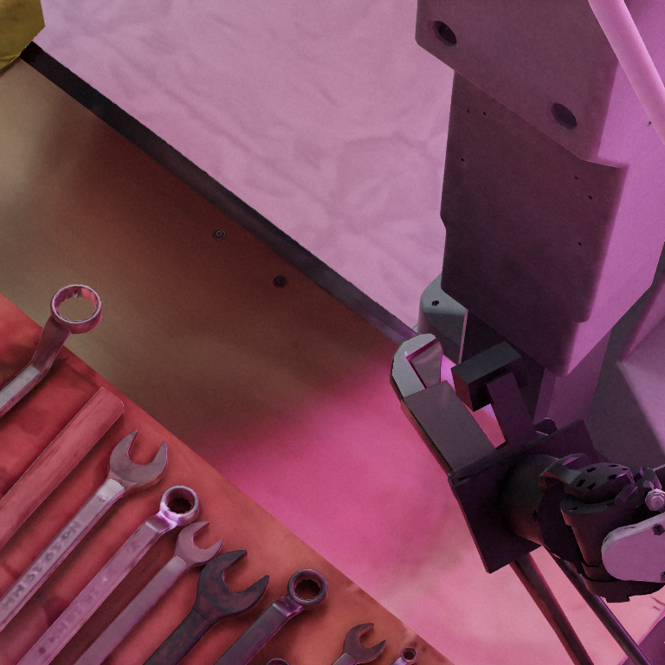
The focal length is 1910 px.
Q: The long ring spanner near (34, 374) — depth? Answer in meters.
A: 1.35
Q: From where this photo was taken, how far away is the pipe wrench near (447, 446)? Answer in meters.
A: 1.37
Q: How far does the camera sit from the spot at (632, 503)? Answer in meters.
A: 1.13
Q: please estimate depth for the spot at (456, 476)
Answer in meters.
A: 1.28
Q: How far from the camera would you say the spot at (506, 558) is? Answer in meters.
A: 1.27
Q: What is the Euclidean distance between the long ring spanner near (34, 374) and the pipe wrench near (447, 446)? Answer in meters.
A: 0.30
Q: how far away is the spot at (14, 425) from the camera in this shot
Answer in meters.
A: 1.34
